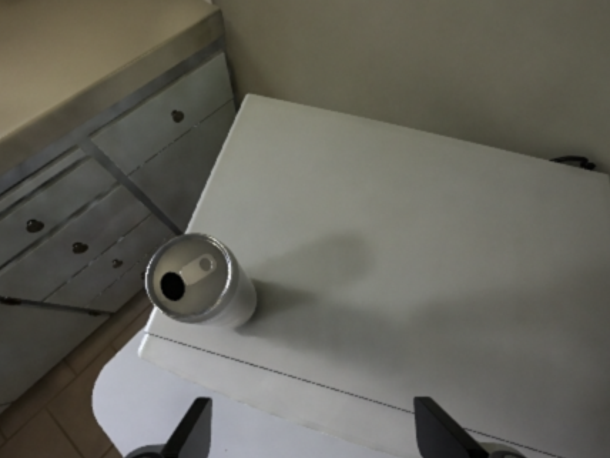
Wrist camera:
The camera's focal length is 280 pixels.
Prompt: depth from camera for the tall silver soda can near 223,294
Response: 17.1 cm

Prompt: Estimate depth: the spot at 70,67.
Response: 54.6 cm

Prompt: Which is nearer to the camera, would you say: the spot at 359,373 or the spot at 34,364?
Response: the spot at 359,373

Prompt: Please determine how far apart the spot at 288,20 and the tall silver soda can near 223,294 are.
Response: 59.5 cm

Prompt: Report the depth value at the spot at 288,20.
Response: 55.0 cm

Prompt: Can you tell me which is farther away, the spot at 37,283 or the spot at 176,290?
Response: the spot at 37,283

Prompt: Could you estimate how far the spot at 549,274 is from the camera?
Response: 34.9 cm

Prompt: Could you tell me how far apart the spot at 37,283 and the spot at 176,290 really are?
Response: 90.5 cm

